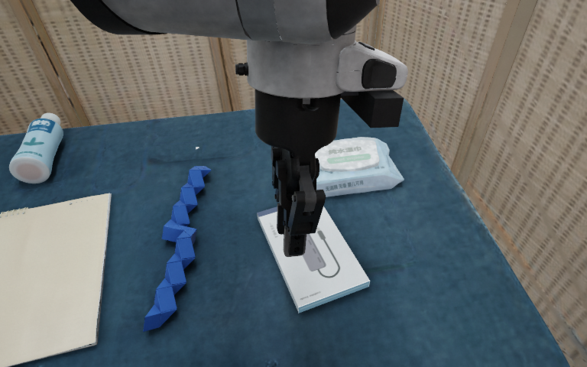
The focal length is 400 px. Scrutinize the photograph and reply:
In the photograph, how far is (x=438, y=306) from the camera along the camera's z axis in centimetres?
56.4

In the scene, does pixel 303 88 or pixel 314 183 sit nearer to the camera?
pixel 303 88

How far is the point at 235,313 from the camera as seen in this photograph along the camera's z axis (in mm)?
567

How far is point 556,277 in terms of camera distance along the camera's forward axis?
97.3 cm

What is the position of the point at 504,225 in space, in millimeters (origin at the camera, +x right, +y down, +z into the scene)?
(543, 109, 1025)

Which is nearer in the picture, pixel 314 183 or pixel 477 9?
pixel 314 183

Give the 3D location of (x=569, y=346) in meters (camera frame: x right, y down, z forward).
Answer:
(0.722, 0.426, 1.038)

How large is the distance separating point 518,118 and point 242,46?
0.768m

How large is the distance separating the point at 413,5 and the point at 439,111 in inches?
11.41

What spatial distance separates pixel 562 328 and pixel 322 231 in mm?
811

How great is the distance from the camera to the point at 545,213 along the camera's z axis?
0.915m

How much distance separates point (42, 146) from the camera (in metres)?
0.763

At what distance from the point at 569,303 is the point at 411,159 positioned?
1.946ft

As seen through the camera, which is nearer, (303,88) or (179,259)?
(303,88)

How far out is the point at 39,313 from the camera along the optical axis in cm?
56.8

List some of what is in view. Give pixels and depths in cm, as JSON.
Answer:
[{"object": "blue snake puzzle", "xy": [173, 277], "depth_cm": 57.5}, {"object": "bottle", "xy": [31, 171], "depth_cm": 74.3}]

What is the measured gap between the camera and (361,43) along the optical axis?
13.46 inches

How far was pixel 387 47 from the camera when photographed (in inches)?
48.95
